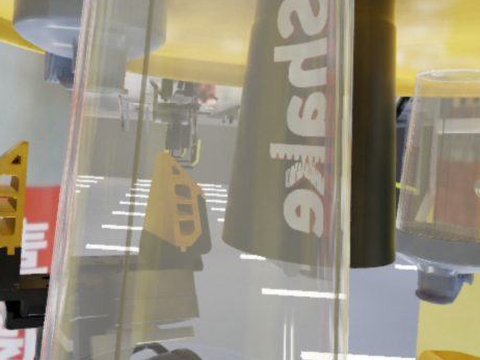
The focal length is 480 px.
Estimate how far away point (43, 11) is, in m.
0.26
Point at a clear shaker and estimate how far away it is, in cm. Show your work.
Pixel: (465, 175)
Edges: (447, 239), (459, 66)
Size in pixels = √((459 - 447)² + (239 - 66)²) = 173 px
Physical size ≈ 14.9 cm
Distance from the camera = focal length · physical size / size in pixels = 480 · 14.9 / 173 = 41.3 cm
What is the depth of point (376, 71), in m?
0.22
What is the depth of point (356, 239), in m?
0.21
